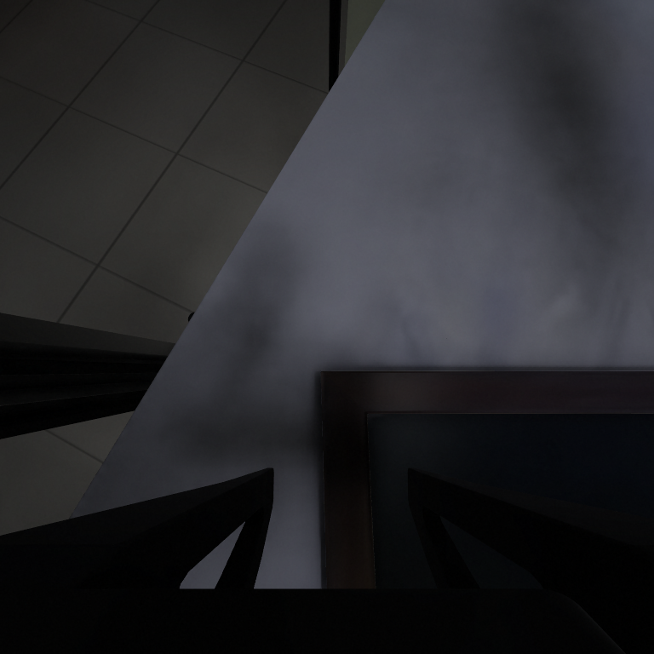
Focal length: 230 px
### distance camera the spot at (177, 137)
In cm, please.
106.7 cm

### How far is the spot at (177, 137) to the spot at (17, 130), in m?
0.742 m

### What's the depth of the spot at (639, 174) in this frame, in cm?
17.5 cm

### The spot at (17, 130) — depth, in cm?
107.3 cm

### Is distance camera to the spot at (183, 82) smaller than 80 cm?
No

